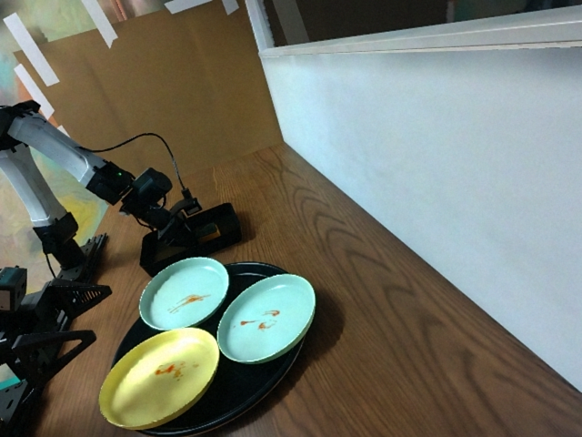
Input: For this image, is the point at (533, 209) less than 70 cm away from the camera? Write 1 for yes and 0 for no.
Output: 1
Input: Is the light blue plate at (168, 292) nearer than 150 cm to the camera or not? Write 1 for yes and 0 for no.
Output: 1
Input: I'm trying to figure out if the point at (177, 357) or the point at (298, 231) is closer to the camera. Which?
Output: the point at (177, 357)
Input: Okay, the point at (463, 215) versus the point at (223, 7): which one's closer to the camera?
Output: the point at (463, 215)
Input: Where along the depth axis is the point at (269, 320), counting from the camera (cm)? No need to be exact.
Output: ~58 cm
